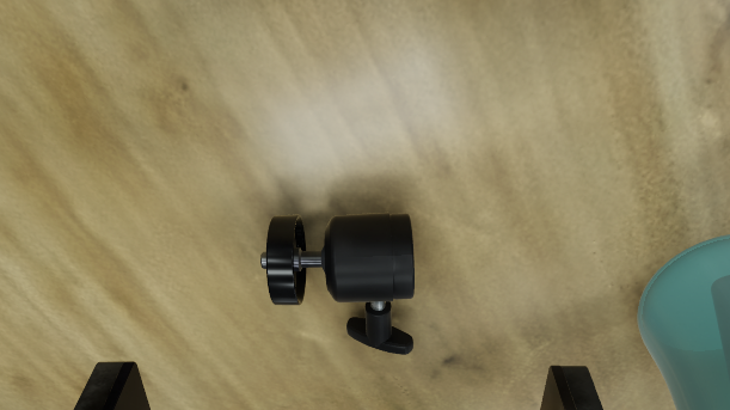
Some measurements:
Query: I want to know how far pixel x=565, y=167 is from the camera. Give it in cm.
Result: ~19.7 centimetres.
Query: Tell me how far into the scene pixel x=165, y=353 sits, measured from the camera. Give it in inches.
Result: ~9.7 inches.
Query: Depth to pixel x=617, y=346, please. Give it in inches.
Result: ~9.5 inches.
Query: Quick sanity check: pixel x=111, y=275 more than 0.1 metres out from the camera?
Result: Yes.
